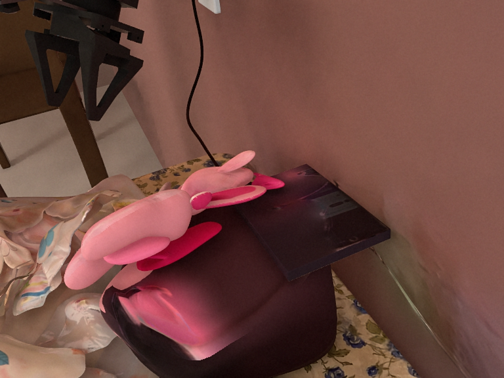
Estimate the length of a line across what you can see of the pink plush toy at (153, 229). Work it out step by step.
Physical size: about 22.3 cm
Edge pixels: (70, 288), (243, 167)
Apparent size = sqrt((243 - 70)^2 + (288 - 167)^2) = 211 px
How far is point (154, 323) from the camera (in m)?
0.420
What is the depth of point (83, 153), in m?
1.750
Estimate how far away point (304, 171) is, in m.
0.559
